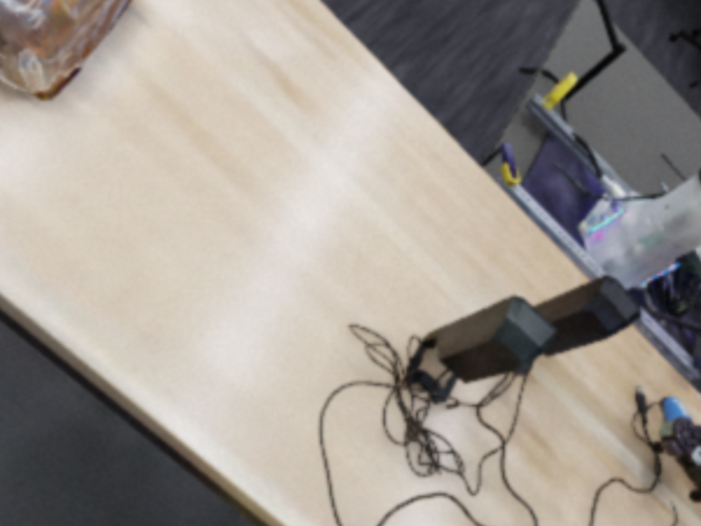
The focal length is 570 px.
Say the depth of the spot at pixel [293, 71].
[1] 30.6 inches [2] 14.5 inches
[1] 30.6 inches
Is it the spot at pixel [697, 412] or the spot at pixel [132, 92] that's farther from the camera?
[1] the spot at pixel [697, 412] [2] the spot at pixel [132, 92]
[1] the spot at pixel [697, 412]
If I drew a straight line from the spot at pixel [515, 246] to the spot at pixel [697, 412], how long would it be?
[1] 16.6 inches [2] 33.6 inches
[1] 16.6 inches
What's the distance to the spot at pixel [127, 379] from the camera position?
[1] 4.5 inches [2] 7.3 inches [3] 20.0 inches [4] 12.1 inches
[3] 20.0 inches
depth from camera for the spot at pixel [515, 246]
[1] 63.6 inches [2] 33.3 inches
[2] 33.3 inches
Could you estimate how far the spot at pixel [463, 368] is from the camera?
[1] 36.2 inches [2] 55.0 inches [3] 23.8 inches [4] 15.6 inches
[3] 23.8 inches
